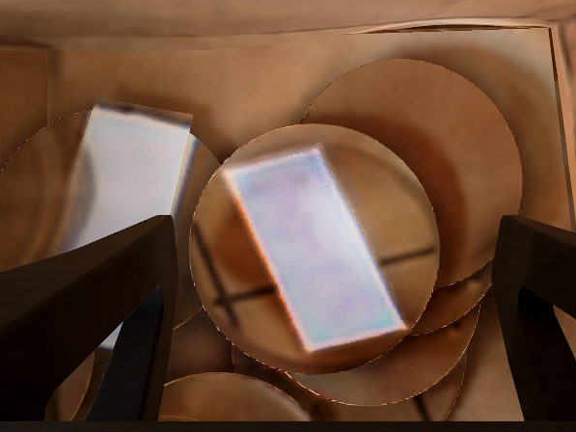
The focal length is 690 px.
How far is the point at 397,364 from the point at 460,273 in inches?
0.90

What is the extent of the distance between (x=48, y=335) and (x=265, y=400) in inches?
3.04

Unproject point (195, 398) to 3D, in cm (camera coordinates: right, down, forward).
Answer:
(-1.8, 3.6, 13.7)

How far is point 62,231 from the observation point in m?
0.139

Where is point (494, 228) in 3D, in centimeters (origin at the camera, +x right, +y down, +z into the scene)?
(4.3, 0.3, 14.4)

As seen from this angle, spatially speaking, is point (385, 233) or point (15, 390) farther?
point (385, 233)

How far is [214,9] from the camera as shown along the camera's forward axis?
0.129m

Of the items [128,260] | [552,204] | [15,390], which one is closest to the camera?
[15,390]

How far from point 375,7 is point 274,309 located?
6.3 cm

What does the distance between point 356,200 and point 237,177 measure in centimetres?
2.4

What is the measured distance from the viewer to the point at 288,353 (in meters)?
0.135

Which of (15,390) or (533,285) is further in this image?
(533,285)

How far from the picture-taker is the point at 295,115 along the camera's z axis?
0.155m

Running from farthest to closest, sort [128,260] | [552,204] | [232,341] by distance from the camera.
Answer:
1. [552,204]
2. [232,341]
3. [128,260]

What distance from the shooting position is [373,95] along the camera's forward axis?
0.146 m

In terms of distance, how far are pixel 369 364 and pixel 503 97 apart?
0.230 feet

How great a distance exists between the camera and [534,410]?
0.107 metres

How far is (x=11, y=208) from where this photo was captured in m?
0.139

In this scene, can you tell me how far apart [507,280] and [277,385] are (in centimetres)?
5.2

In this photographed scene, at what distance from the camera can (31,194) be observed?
140mm

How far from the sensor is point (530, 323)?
4.40 inches

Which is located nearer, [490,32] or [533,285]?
[533,285]

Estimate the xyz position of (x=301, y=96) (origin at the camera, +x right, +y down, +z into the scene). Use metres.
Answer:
(0.003, -0.027, 0.156)
